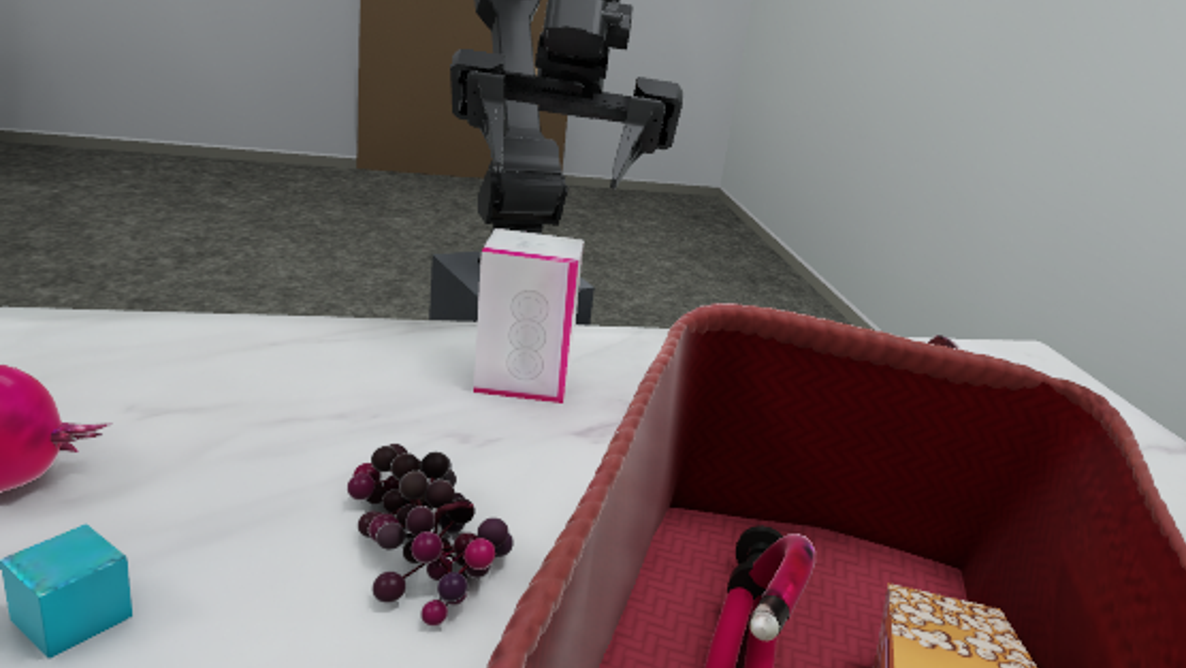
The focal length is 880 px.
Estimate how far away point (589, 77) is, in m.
0.729
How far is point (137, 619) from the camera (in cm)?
46.8
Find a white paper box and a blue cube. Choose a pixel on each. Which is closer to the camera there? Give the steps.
White paper box: pixel (513, 299), depth: about 71.5 cm
Blue cube: pixel (67, 594), depth: about 43.3 cm
Comparison: 43.3 < 71.5
Closer: blue cube
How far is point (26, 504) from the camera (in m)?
0.537
